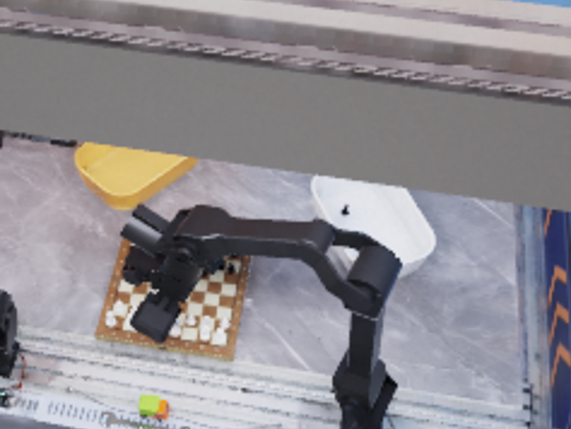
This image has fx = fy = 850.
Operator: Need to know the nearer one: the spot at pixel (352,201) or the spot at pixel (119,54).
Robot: The spot at pixel (119,54).
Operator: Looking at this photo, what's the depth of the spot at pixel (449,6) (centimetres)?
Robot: About 47.8 centimetres.
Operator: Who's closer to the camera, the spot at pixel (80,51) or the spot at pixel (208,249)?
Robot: The spot at pixel (80,51).
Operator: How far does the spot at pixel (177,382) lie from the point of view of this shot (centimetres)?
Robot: About 139.6 centimetres.
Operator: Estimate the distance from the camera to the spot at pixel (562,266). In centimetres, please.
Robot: About 157.5 centimetres.
